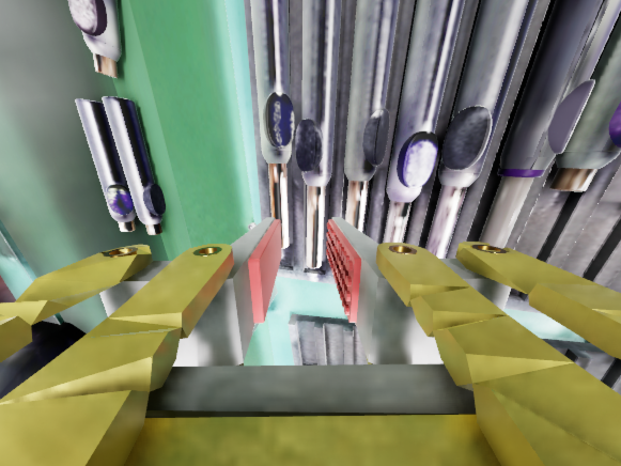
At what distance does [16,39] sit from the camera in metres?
0.22

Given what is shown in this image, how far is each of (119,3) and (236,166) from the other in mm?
175

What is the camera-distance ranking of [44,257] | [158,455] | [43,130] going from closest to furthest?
[158,455] → [43,130] → [44,257]

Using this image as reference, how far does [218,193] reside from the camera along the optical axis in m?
0.23

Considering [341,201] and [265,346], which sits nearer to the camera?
[341,201]

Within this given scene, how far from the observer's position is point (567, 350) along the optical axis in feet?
0.66

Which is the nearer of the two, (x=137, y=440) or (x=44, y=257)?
(x=137, y=440)

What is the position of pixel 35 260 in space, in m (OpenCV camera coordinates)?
(-0.534, 0.055, 0.360)

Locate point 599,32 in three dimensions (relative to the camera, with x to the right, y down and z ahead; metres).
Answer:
(0.149, -0.103, 0.114)

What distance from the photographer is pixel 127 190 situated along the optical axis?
0.24 meters

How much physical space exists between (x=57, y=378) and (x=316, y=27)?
188 mm

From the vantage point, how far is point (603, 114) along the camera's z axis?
12.6cm

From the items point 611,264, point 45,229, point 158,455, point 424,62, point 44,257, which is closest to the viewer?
point 158,455

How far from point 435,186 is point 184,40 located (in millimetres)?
265

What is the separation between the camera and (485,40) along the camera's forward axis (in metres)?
0.12

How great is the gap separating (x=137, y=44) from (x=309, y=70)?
0.19 metres

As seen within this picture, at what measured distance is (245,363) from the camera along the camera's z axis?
0.34 meters

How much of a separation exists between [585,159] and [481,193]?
0.05 metres

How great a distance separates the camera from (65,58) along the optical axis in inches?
8.44

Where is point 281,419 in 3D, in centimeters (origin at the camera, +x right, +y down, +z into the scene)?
(-0.3, 1.7, 1.7)

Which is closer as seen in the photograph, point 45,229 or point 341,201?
point 341,201

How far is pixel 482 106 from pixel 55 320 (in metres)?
0.79

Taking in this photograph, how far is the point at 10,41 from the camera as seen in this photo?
0.22 metres
